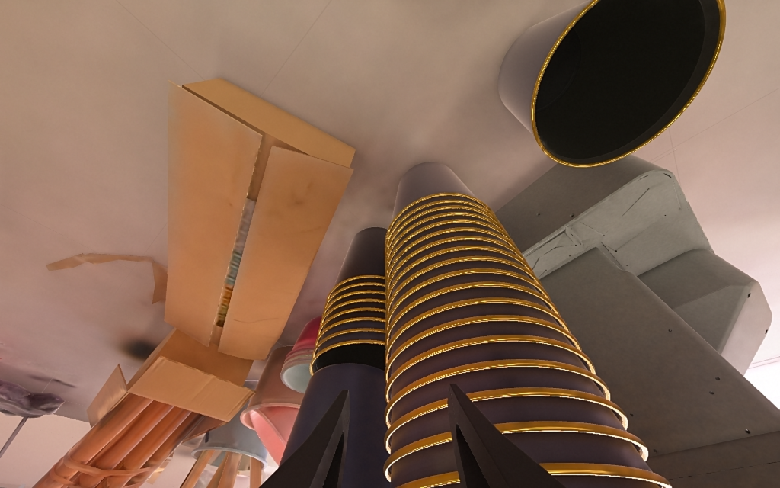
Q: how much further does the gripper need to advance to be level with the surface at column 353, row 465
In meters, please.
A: Approximately 0.159m.
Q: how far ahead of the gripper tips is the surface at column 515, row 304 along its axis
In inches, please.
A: Approximately 6.5in.
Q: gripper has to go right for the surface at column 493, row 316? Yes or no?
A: Yes.
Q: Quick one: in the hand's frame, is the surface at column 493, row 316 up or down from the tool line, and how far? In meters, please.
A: Down by 0.048m.
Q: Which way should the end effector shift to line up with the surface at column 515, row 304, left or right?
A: Right.
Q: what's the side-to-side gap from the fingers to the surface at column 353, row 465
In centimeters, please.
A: Left by 5.4cm.
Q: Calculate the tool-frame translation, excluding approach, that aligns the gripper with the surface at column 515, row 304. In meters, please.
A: Right by 0.136m and down by 0.050m.
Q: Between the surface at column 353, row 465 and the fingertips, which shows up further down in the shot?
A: The surface at column 353, row 465.
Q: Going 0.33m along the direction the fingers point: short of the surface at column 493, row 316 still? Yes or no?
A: No.
